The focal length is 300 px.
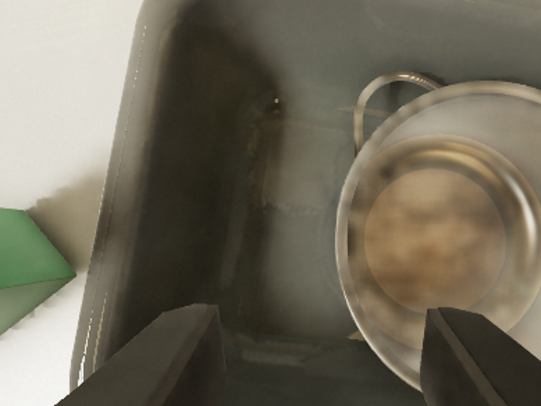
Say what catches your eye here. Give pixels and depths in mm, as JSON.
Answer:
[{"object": "pot", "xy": [491, 212], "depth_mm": 147}]

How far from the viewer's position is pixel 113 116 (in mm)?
110

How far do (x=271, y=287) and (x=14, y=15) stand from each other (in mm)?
138

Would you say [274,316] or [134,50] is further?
[274,316]

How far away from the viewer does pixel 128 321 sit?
10.3 cm

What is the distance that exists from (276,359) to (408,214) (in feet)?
0.329

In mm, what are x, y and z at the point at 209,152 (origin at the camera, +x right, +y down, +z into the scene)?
(-23, -21, 137)

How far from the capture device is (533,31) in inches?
3.93

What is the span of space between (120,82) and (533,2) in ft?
0.467

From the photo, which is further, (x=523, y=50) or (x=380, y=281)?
(x=380, y=281)

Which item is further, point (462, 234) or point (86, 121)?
point (462, 234)

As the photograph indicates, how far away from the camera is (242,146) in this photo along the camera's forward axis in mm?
160

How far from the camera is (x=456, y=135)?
145mm

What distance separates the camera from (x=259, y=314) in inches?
6.12

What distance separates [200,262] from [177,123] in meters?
0.059

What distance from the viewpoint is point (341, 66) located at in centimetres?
13.8

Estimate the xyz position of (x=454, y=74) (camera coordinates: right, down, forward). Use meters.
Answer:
(0.083, -0.057, 0.126)

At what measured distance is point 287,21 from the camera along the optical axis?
4.91 inches
